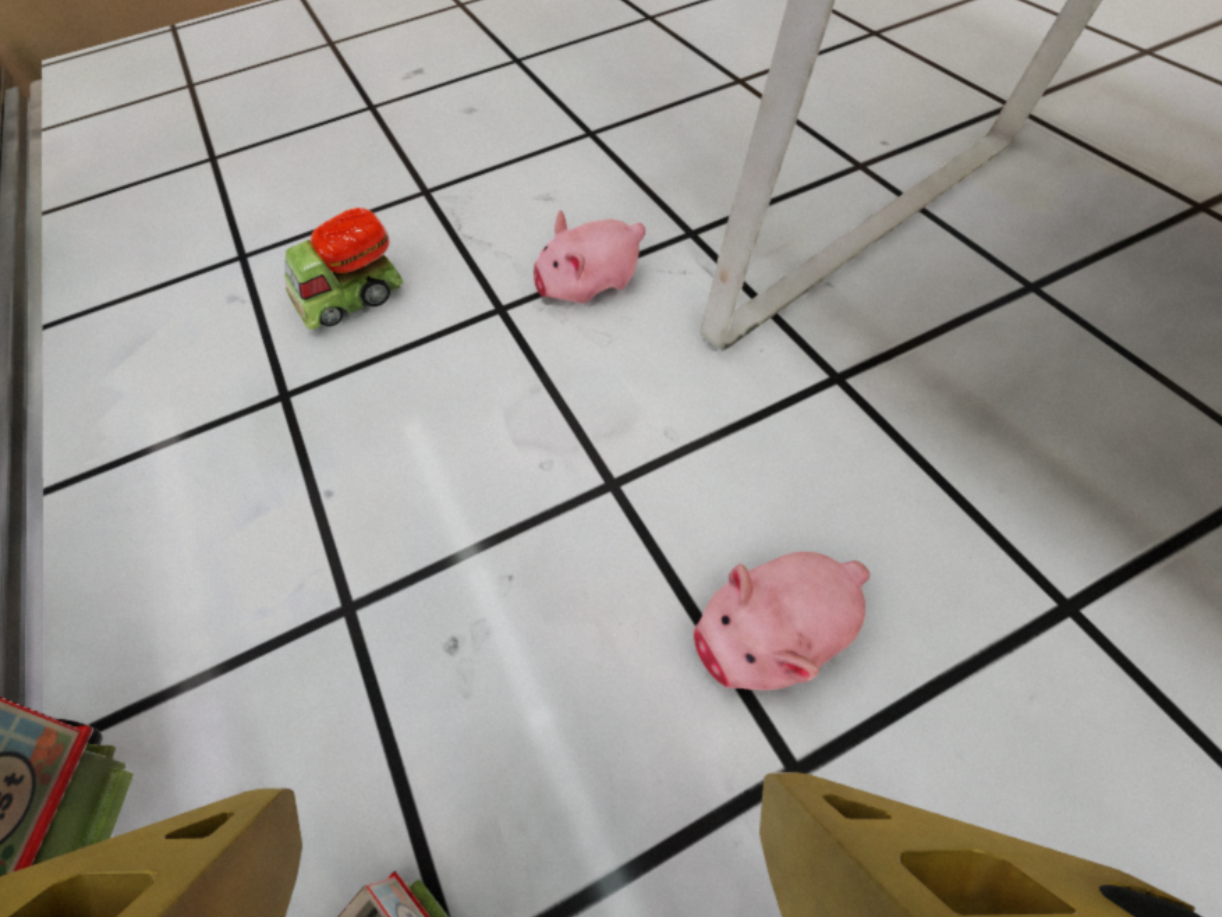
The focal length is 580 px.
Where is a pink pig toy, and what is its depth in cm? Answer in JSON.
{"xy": [806, 602], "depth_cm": 15.5}
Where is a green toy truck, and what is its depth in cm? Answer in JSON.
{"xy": [344, 247], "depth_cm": 23.7}
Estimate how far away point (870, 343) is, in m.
0.232
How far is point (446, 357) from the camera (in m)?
0.246
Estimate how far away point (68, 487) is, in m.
0.226
